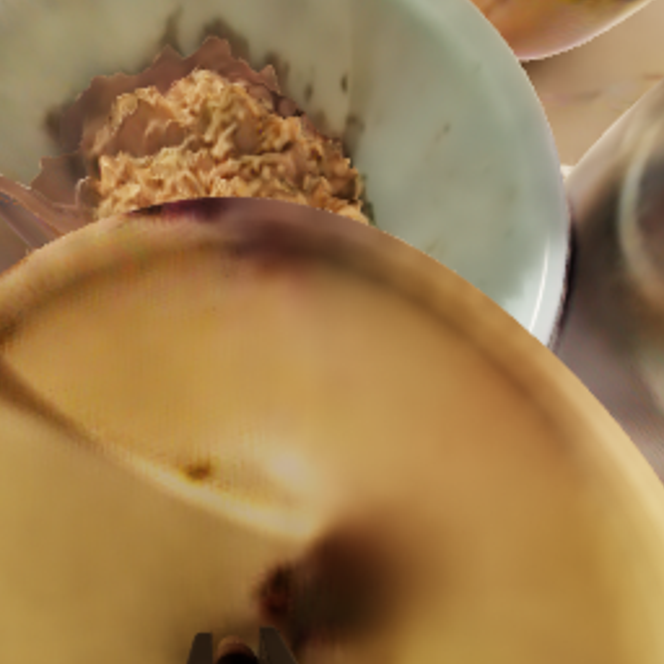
dist the spot at (149, 180) to the spot at (535, 374)?
(A) 7.5cm
(B) 4.2cm
(C) 13.2cm
(D) 23.2cm
(D)
Which one is less deep in the scene, the spot at (317, 35) or the spot at (11, 429)?
(A) the spot at (11, 429)
(B) the spot at (317, 35)
(A)
How far is it from the spot at (11, 429) over to the spot at (538, 431)?
(A) 25.9cm
(B) 18.3cm
(C) 36.7cm
(D) 13.0cm
(D)
distance from camera to the spot at (11, 616)?
(A) 10.7cm
(B) 6.6cm
(B)
Distance of the spot at (317, 35) relative to the spot at (11, 616)?
(A) 33.3cm
(B) 19.2cm
(A)
What depth would a depth sensor at the camera report for the spot at (538, 431)?
(A) 23.9cm
(B) 12.0cm
(B)
How far does the spot at (535, 374) lie from the point of view of this shot?
(A) 6.1cm
(B) 11.8cm
(B)
What's the depth to the spot at (149, 180)?
(A) 11.0cm
(B) 23.7cm
(B)
